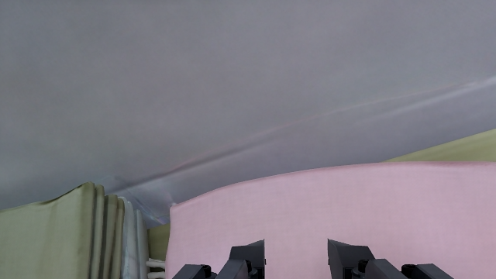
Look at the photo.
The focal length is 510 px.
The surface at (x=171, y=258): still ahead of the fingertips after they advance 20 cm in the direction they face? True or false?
false
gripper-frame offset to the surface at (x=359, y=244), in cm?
right 4.2 cm, then down 2.2 cm, then forward 7.3 cm
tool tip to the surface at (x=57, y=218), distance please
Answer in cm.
17.1 cm
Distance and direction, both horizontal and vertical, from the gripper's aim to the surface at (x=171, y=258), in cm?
left 7.8 cm, then down 4.4 cm
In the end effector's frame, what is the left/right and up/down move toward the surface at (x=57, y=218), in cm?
left 14.7 cm, then down 1.3 cm
